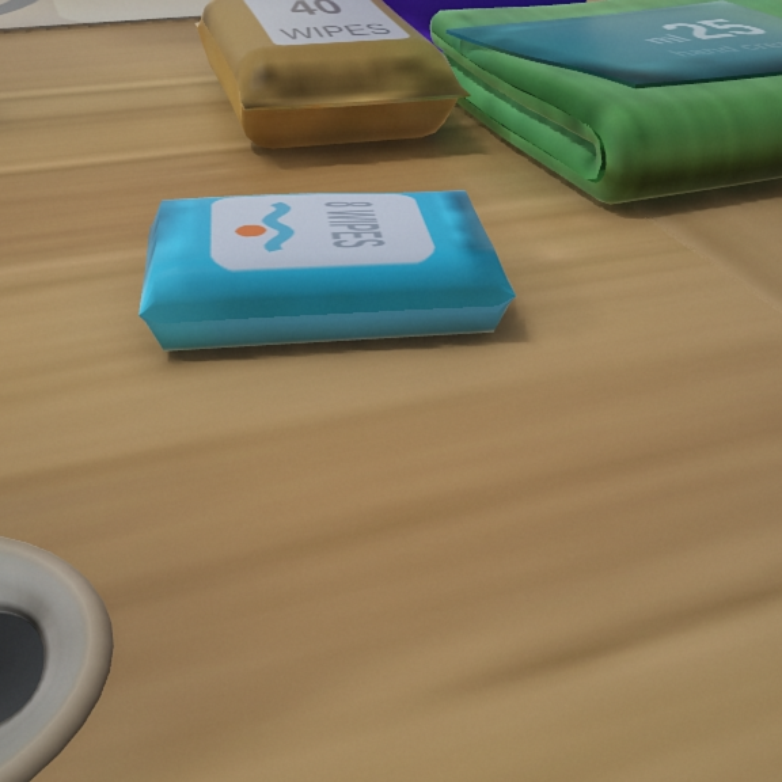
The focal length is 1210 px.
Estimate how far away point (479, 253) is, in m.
0.28
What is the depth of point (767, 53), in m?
0.40
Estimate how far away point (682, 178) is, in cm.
35.6
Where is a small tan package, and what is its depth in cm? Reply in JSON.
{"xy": [287, 71], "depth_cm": 38.6}
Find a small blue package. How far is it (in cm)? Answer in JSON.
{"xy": [323, 277], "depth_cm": 26.9}
